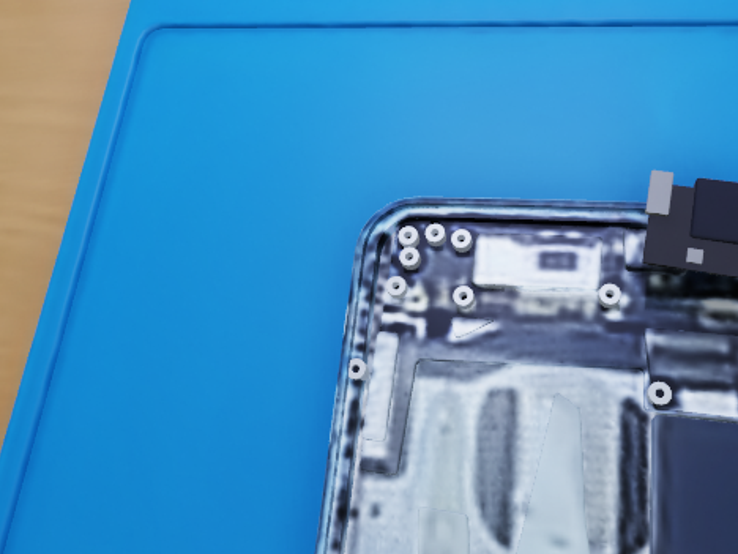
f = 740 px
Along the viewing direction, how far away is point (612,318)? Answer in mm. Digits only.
104
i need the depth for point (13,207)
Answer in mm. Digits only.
140
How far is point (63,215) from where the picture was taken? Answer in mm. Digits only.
137
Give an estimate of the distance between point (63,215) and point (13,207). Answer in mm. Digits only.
11
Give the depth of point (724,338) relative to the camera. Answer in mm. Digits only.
98
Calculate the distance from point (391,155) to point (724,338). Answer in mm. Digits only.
58
